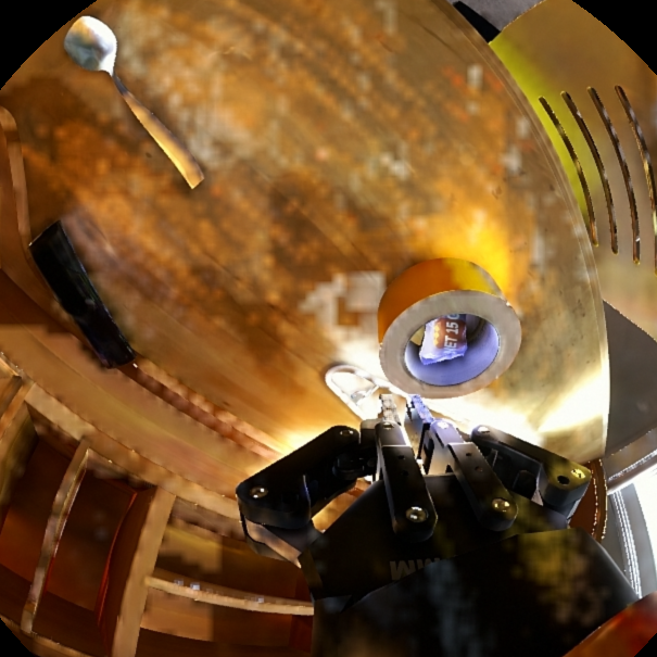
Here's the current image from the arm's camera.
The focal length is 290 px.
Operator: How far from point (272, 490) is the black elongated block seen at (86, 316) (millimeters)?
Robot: Around 320 mm, point to point.
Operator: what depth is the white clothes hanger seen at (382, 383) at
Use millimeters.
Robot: The camera is 304 mm from the white clothes hanger seen at (382, 383).
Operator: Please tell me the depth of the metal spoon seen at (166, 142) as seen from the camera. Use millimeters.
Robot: It's roughly 165 mm from the lens.
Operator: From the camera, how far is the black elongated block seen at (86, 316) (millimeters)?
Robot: Its depth is about 255 mm.
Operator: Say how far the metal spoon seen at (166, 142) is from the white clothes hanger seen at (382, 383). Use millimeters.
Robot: Straight line: 300 mm.
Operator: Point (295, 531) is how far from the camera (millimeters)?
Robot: Its depth is about 70 mm.
